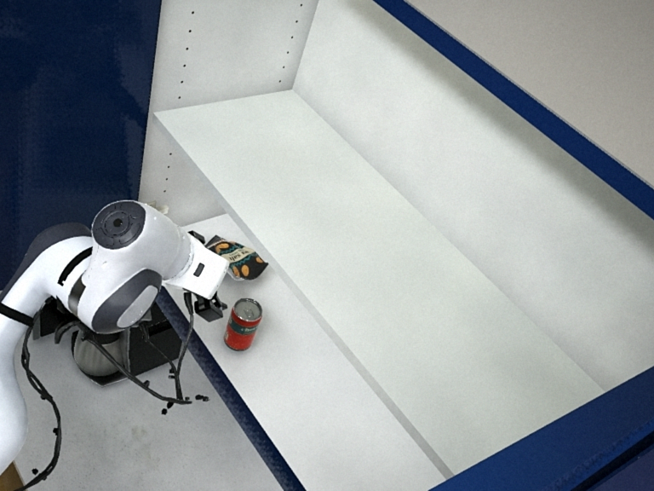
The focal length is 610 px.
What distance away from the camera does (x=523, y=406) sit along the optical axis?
2.775 ft

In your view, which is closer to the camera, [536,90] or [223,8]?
[536,90]

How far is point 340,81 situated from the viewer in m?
1.140

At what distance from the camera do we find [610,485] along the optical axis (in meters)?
0.537

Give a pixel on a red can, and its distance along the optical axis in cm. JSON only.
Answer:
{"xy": [252, 310], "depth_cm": 111.3}

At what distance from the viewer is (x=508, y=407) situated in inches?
32.91

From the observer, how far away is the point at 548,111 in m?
0.508

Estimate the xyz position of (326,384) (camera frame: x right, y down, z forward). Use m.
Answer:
(-0.001, 0.268, 1.166)

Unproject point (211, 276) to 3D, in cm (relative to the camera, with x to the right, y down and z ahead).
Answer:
(-16.8, 4.5, 87.5)

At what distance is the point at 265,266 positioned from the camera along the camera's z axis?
1270 mm

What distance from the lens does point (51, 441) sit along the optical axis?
5.134 ft

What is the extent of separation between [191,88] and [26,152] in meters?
0.295

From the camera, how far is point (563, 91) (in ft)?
1.622

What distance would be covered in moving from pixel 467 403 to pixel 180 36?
2.351 ft

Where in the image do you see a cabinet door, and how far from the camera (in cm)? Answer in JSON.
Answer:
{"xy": [571, 444], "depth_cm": 27.0}

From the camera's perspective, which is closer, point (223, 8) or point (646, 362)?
point (646, 362)

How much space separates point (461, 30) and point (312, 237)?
468 millimetres

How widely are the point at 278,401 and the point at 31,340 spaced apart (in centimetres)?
99.7

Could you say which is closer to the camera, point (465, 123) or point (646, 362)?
point (646, 362)
